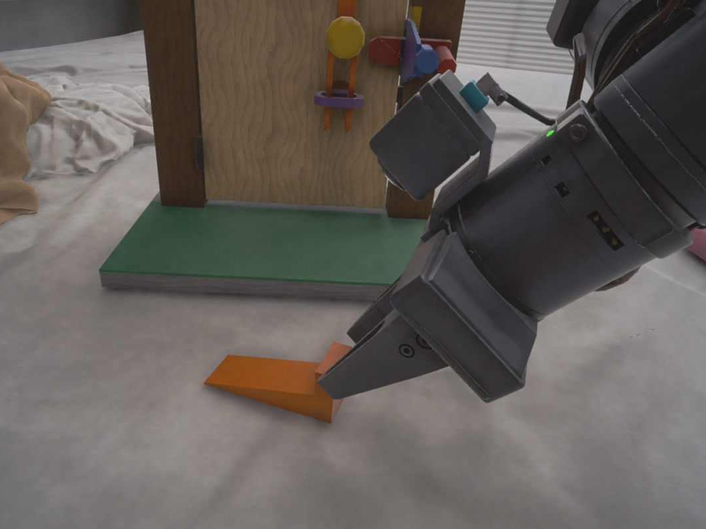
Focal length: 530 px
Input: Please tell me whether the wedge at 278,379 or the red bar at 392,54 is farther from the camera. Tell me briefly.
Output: I think the red bar.
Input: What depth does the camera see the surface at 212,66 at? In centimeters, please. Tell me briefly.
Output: I'd say 39.1 centimetres.
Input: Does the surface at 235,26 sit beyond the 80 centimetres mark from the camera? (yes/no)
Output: no
